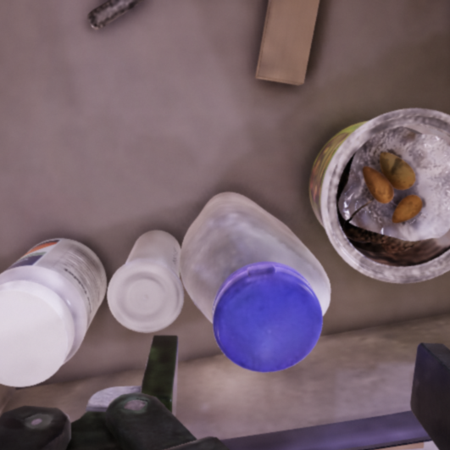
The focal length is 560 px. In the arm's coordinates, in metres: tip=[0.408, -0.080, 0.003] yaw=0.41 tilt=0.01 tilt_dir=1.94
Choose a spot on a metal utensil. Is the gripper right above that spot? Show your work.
Metal utensil: at (122, 7)
Going straight down, the gripper lands at: (272, 315)
Offset right in the image ≈ -0.070 m
Offset up in the image ≈ 0.127 m
Image right, in the arm's axes = (cos(yaw), sin(yaw)) = (cos(0.41), sin(0.41)) = (0.917, 0.399)
Image up, in the arm's axes = (-sin(yaw), cos(yaw)) = (-0.399, 0.917)
Move = offset right * image right + offset up * image up = -0.070 * (0.917, 0.399) + 0.127 * (-0.399, 0.917) = (-0.115, 0.089) m
Goal = tip + move = (0.408, -0.080) + (-0.115, 0.089) = (0.293, 0.009) m
Distance to move = sqrt((-0.115)^2 + 0.089^2) = 0.145 m
Lined up (within 0.02 m)? 0.145 >= 0.02, so no
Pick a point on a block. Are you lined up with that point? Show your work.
Block: at (281, 58)
Going straight down, the gripper lands at: (272, 315)
Offset right in the image ≈ 0.016 m
Offset up in the image ≈ 0.102 m
Image right, in the arm's axes = (cos(yaw), sin(yaw)) = (cos(0.41), sin(0.41)) = (0.917, 0.399)
Image up, in the arm's axes = (-sin(yaw), cos(yaw)) = (-0.399, 0.917)
Move = offset right * image right + offset up * image up = 0.016 * (0.917, 0.399) + 0.102 * (-0.399, 0.917) = (-0.026, 0.100) m
Goal = tip + move = (0.408, -0.080) + (-0.026, 0.100) = (0.382, 0.020) m
Distance to move = sqrt((-0.026)^2 + 0.100^2) = 0.103 m
Lined up (within 0.02 m)? 0.103 >= 0.02, so no
